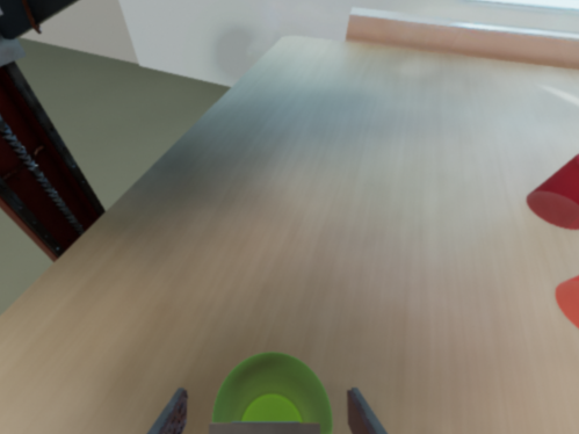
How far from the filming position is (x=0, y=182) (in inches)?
17.14

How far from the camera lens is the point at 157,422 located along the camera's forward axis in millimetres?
138

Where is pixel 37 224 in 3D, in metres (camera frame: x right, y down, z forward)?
(-0.466, 0.015, 0.510)

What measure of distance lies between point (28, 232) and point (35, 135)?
0.182 meters

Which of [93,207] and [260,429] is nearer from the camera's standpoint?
[260,429]

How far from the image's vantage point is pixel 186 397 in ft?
0.548

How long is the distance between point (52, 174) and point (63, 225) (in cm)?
11.6

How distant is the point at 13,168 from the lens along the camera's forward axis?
47.9 centimetres

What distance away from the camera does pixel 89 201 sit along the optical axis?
2.027 feet

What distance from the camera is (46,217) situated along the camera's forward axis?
0.560 meters

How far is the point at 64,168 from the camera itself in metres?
0.552

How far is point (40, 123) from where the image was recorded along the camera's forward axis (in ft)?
1.569

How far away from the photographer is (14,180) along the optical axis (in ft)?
1.593

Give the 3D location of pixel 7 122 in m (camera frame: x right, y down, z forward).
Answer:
(-0.468, -0.155, 0.454)

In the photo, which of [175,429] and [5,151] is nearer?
[175,429]

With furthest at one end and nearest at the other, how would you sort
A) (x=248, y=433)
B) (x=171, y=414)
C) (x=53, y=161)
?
1. (x=53, y=161)
2. (x=171, y=414)
3. (x=248, y=433)

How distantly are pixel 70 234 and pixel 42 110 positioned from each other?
0.277 metres

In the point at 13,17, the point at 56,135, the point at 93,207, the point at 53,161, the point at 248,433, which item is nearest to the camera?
the point at 248,433

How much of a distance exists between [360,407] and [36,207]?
2.159 feet

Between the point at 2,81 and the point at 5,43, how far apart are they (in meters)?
0.084

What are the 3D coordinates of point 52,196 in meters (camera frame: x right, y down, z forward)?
(-0.453, -0.038, 0.530)

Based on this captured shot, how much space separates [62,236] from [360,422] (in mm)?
699

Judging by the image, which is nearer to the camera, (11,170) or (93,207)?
(11,170)
